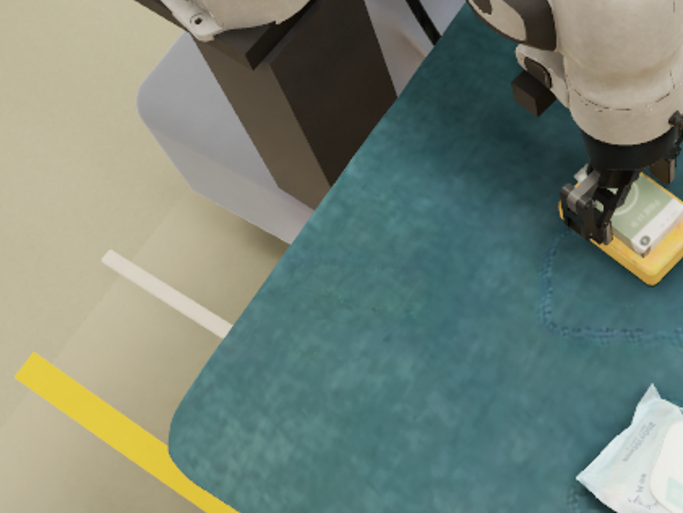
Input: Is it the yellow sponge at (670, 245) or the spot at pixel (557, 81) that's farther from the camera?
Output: the yellow sponge at (670, 245)
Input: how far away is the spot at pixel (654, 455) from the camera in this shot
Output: 0.882 m
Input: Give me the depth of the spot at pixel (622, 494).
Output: 0.879 m
